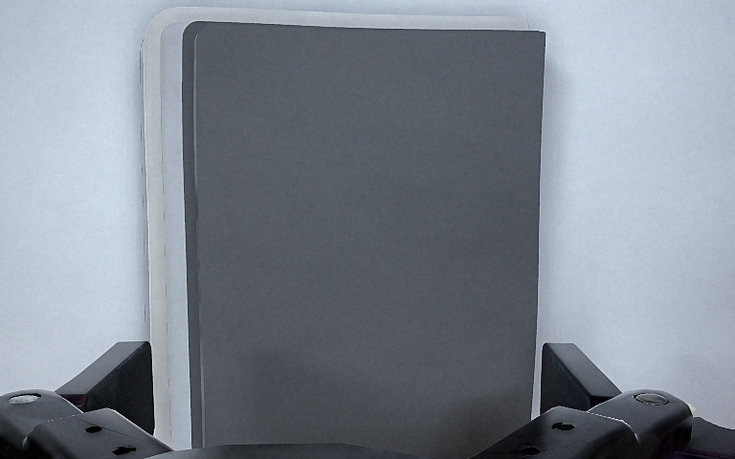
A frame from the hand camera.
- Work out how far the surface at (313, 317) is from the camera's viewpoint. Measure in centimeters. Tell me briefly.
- The surface at (313, 317) is at a depth of 19.1 cm.
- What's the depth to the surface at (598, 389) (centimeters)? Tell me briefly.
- From where the picture was taken, the surface at (598, 389) is about 13.4 cm away.
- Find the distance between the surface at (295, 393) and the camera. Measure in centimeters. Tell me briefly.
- The surface at (295, 393) lies at roughly 19.4 cm from the camera.
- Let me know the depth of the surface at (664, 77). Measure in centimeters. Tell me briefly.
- From where the picture was taken, the surface at (664, 77) is about 20.7 cm away.
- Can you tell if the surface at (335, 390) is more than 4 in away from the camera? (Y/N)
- Y
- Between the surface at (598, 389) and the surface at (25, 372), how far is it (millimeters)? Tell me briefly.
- The real-world distance between the surface at (25, 372) and the surface at (598, 389) is approximately 160 mm.
